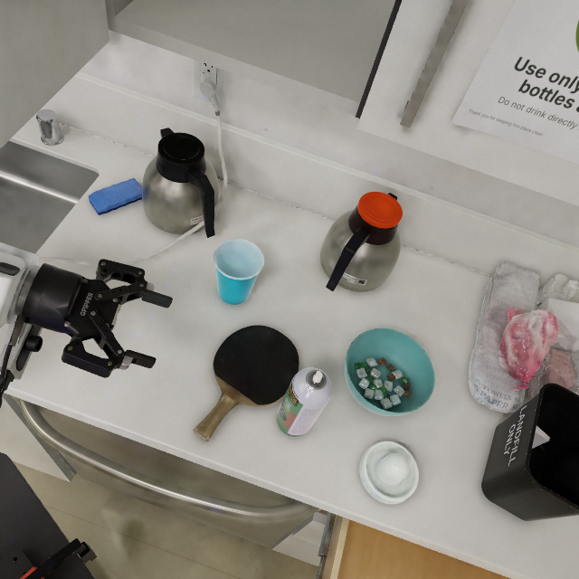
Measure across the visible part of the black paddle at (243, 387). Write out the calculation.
Physical span ≈ 12.6 cm
Endpoints: (212, 369), (273, 404)
Apparent span = sqrt((273 - 212)^2 + (404 - 369)^2) = 70 px
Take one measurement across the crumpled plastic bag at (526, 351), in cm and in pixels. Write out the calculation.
Physical span ≈ 16.3 cm
Endpoints: (517, 390), (536, 310)
Apparent span = sqrt((536 - 517)^2 + (390 - 310)^2) = 82 px
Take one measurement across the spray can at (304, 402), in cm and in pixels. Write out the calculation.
Physical span ≈ 6.3 cm
Endpoints: (286, 391), (320, 413)
Apparent span = sqrt((320 - 286)^2 + (413 - 391)^2) = 40 px
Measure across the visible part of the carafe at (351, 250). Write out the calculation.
Physical span ≈ 16.0 cm
Endpoints: (324, 238), (393, 270)
Apparent span = sqrt((393 - 324)^2 + (270 - 238)^2) = 76 px
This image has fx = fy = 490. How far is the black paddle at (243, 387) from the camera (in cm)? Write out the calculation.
Depth = focal length * physical span / apparent span = 490 * 12.6 / 70 = 88.2 cm
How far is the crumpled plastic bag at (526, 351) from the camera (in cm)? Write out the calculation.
Depth = focal length * physical span / apparent span = 490 * 16.3 / 82 = 97.4 cm
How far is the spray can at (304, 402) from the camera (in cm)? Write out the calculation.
Depth = focal length * physical span / apparent span = 490 * 6.3 / 40 = 77.2 cm
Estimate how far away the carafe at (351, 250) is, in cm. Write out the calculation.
Depth = focal length * physical span / apparent span = 490 * 16.0 / 76 = 103.2 cm
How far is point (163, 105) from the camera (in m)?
1.05
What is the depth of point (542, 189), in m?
0.59
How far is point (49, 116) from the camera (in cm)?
108.8
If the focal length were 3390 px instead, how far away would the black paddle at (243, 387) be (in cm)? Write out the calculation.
Depth = focal length * physical span / apparent span = 3390 * 12.6 / 70 = 610.2 cm
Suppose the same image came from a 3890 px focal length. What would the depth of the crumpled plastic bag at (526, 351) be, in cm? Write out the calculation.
Depth = focal length * physical span / apparent span = 3890 * 16.3 / 82 = 773.3 cm
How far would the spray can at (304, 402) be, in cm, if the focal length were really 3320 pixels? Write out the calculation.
Depth = focal length * physical span / apparent span = 3320 * 6.3 / 40 = 522.9 cm
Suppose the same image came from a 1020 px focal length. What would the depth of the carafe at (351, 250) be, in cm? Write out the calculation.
Depth = focal length * physical span / apparent span = 1020 * 16.0 / 76 = 214.7 cm
